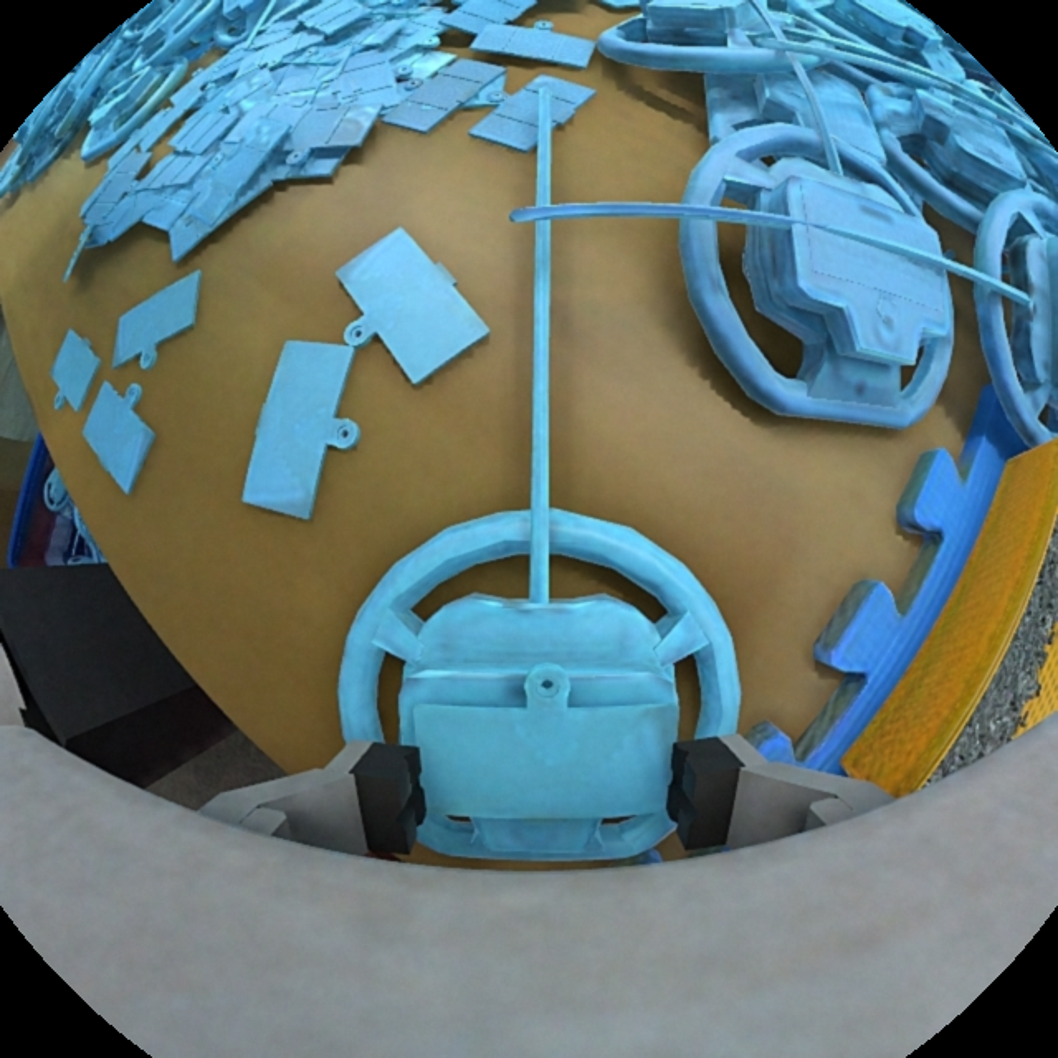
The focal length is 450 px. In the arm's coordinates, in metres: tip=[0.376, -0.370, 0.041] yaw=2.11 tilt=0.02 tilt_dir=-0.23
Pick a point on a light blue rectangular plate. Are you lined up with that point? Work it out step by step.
Light blue rectangular plate: pixel (513, 128)
Spot straight below the gripper: (546, 746)
Error right in the picture ≈ -0.008 m
Error up in the picture ≈ 0.198 m
Picture right, in the arm's axes = (cos(yaw), sin(yaw)) = (cos(2.11), sin(2.11)) = (-0.513, 0.858)
Picture up, in the arm's axes = (-sin(yaw), cos(yaw)) = (-0.858, -0.513)
Move = error right × picture right + error up × picture up = -0.008 × (-0.513, 0.858) + 0.198 × (-0.858, -0.513) = (-0.166, -0.108) m
New position = tip + move = (0.376, -0.370) + (-0.166, -0.108) = (0.210, -0.478) m
Length of the move = √((-0.166)² + (-0.108)²) = 0.198 m
Lined up (within 0.02 m)? 0.198 ≥ 0.02, so no
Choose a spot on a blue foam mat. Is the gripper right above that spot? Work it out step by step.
Blue foam mat: pixel (872, 658)
Spot straight below the gripper: (546, 746)
Error right in the picture ≈ 0.099 m
Error up in the picture ≈ 0.011 m
Picture right, in the arm's axes = (cos(yaw), sin(yaw)) = (cos(2.11), sin(2.11)) = (-0.513, 0.858)
Picture up, in the arm's axes = (-sin(yaw), cos(yaw)) = (-0.858, -0.513)
Move = error right × picture right + error up × picture up = 0.099 × (-0.513, 0.858) + 0.011 × (-0.858, -0.513) = (-0.060, 0.079) m
New position = tip + move = (0.376, -0.370) + (-0.060, 0.079) = (0.316, -0.291) m
Length of the move = √((-0.060)² + 0.079²) = 0.099 m
Lined up (within 0.02 m)? 0.099 ≥ 0.02, so no
